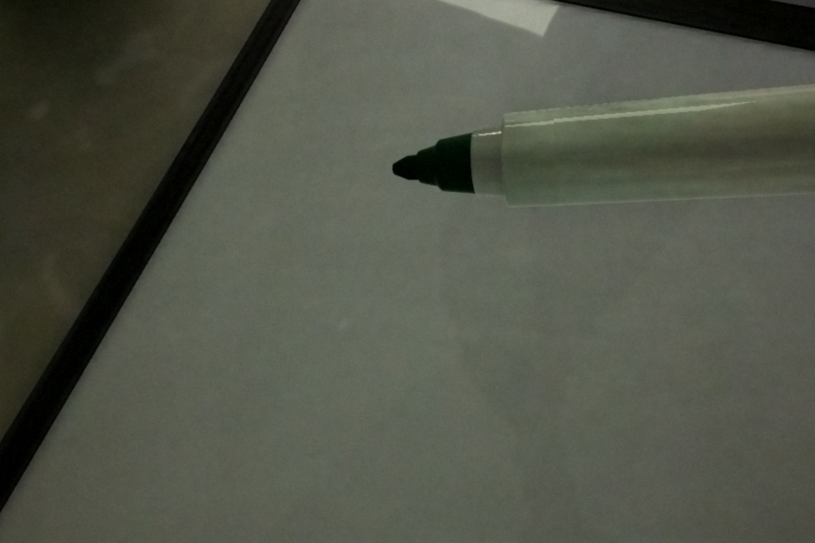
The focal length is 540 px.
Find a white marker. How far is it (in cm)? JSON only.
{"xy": [790, 119], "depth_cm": 8.2}
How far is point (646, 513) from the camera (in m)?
0.146
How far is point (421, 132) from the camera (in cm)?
20.2
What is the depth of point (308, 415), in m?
0.164
